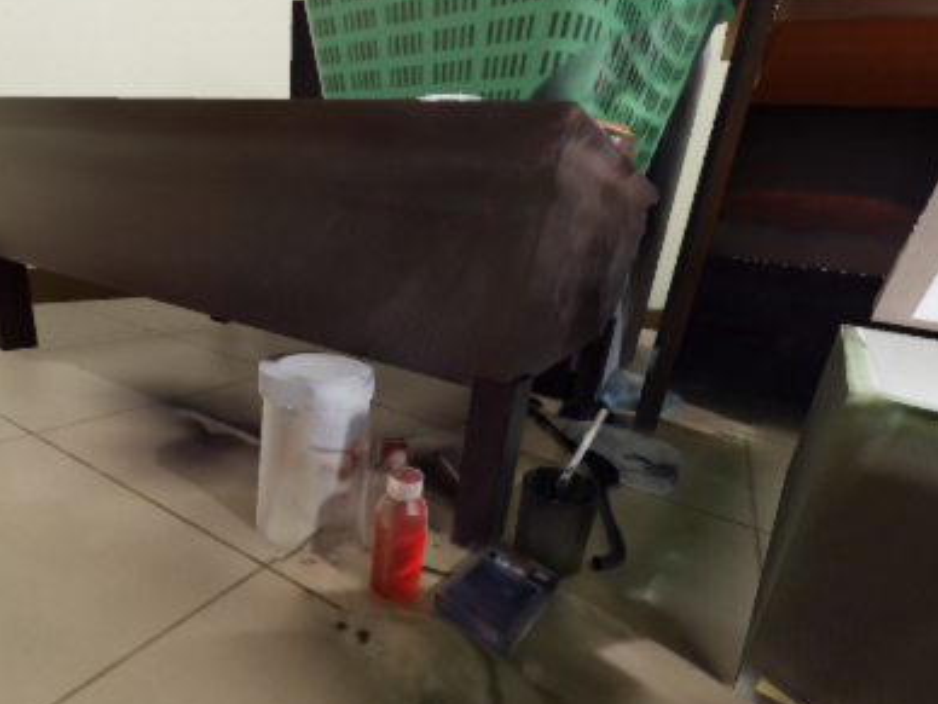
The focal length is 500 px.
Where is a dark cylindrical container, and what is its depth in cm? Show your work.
Location: (547, 533)
Edge pixels: (518, 508), (592, 531)
Apparent size = √((592 - 518)² + (531 - 508)²) = 77 px
Physical size ≈ 7.5 cm
Depth = focal length · physical size / apparent size = 500 · 7.5 / 77 = 48.7 cm
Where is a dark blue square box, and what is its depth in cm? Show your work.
Location: (494, 593)
Edge pixels: (462, 568), (536, 618)
Apparent size = √((536 - 462)² + (618 - 568)²) = 89 px
Physical size ≈ 8.0 cm
Depth = focal length · physical size / apparent size = 500 · 8.0 / 89 = 44.9 cm
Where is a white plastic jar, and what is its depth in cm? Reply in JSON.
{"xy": [296, 412], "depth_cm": 44.3}
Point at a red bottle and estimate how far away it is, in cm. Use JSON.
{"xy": [400, 521], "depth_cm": 40.6}
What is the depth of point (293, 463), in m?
0.459
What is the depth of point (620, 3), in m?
0.538
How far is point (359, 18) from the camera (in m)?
0.675
